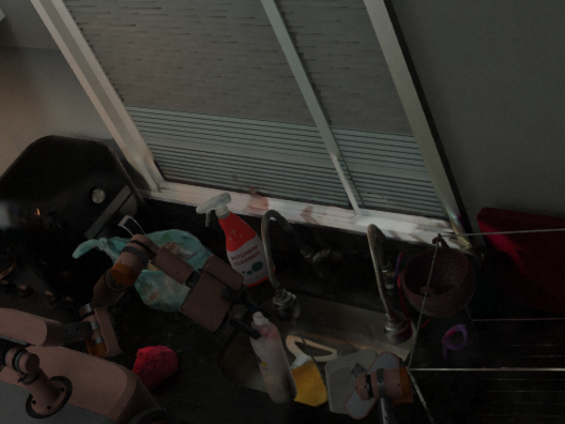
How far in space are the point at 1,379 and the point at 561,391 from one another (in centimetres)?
108.3

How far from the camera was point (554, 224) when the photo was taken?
215.0 cm

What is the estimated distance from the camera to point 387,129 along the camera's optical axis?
2.317 m

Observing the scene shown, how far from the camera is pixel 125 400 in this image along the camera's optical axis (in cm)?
187.2

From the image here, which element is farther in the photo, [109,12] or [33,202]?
[33,202]

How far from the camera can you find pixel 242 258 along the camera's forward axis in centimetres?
270.0

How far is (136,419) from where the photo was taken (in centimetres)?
185.3

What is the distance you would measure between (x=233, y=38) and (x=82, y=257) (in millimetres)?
775

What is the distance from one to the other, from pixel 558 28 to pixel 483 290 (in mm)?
700

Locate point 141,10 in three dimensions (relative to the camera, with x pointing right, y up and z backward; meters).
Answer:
(-0.312, 0.447, -2.455)

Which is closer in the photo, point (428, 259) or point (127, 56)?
point (428, 259)

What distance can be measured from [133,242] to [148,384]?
52.6 cm

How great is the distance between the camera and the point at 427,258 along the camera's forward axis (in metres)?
2.201

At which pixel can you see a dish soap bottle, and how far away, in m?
[276, 356], 2.313 m

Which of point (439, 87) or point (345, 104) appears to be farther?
point (345, 104)

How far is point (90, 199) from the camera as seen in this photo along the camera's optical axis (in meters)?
2.774

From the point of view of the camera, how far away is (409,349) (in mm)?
2611

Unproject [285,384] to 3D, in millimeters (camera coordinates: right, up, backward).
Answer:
(6, -369, -2368)
